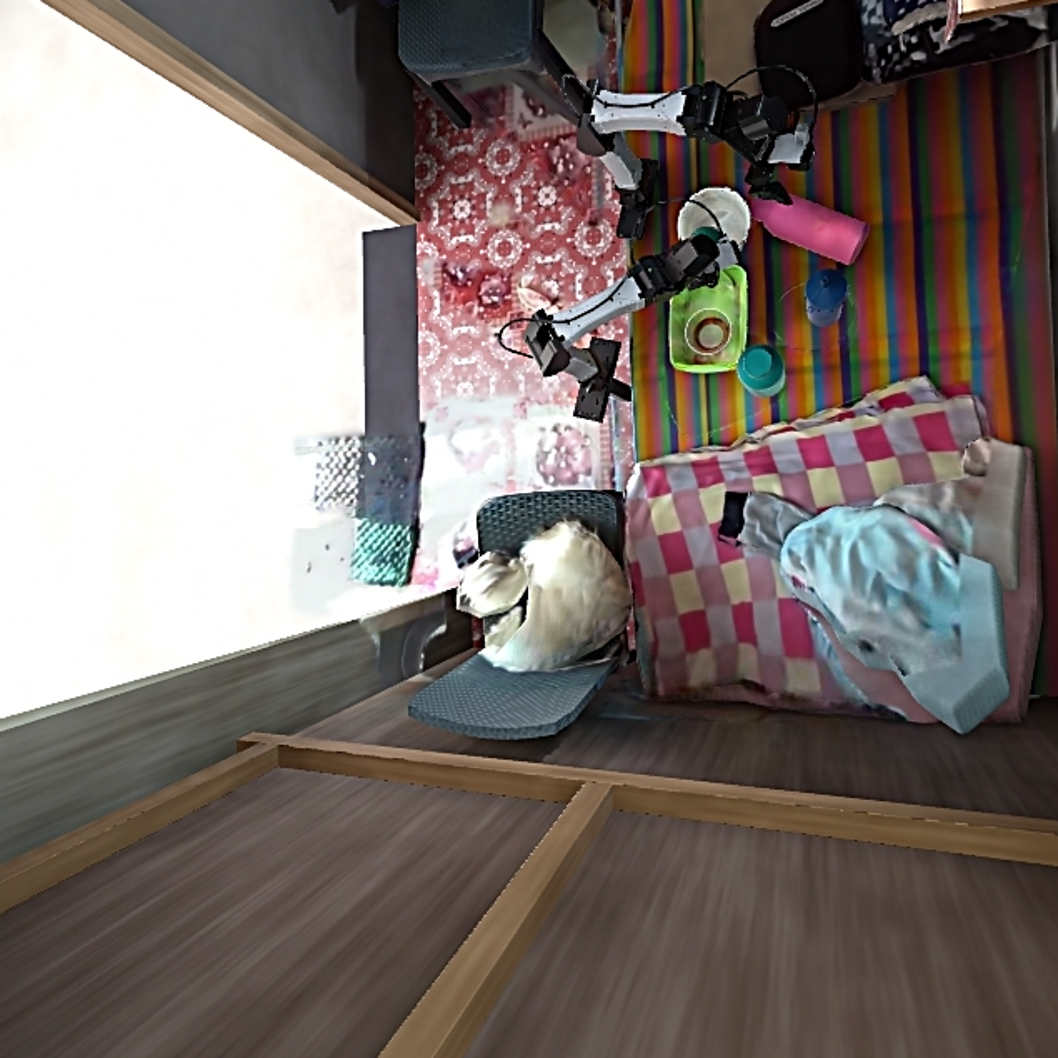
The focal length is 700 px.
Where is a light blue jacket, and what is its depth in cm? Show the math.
Pixel: (937, 595)
Opposite edges: (836, 636), (920, 523)
Size in pixels = √((920 - 836)² + (636 - 523)²) = 141 px
Physical size ≈ 27.9 cm
Depth = focal length × physical size / size in pixels = 700 × 27.9 / 141 = 138.5 cm
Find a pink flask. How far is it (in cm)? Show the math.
Pixel: (827, 237)
Opposite edges: (751, 203), (862, 246)
Size in pixels = √((862 - 751)² + (246 - 203)²) = 119 px
Physical size ≈ 26.8 cm
Depth = focal length × physical size / size in pixels = 700 × 26.8 / 119 = 157.6 cm
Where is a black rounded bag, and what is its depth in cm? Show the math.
Pixel: (805, 20)
Opposite edges: (754, 45), (857, 36)
Size in pixels = √((857 - 754)² + (45 - 36)²) = 103 px
Physical size ≈ 22.4 cm
Depth = focal length × physical size / size in pixels = 700 × 22.4 / 103 = 152.2 cm
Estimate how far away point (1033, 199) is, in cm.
151.3
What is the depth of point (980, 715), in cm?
138.4
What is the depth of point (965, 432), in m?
1.519
